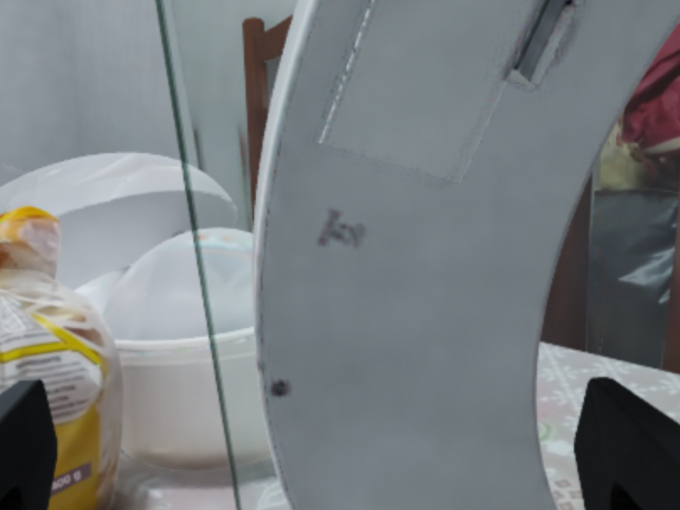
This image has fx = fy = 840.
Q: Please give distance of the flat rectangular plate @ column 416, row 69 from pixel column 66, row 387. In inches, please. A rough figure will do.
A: Approximately 12 inches
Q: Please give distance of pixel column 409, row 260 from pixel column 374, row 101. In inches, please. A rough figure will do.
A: Approximately 1 inch
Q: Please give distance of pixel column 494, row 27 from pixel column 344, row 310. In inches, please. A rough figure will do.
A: Approximately 2 inches
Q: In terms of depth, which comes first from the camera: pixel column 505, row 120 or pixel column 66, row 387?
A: Pixel column 505, row 120
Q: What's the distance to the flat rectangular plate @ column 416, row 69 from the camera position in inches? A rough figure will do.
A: Approximately 5 inches
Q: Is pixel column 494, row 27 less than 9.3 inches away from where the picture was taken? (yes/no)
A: Yes
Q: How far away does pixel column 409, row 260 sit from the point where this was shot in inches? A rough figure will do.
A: Approximately 5 inches
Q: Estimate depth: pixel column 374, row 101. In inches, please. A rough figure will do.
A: Approximately 5 inches
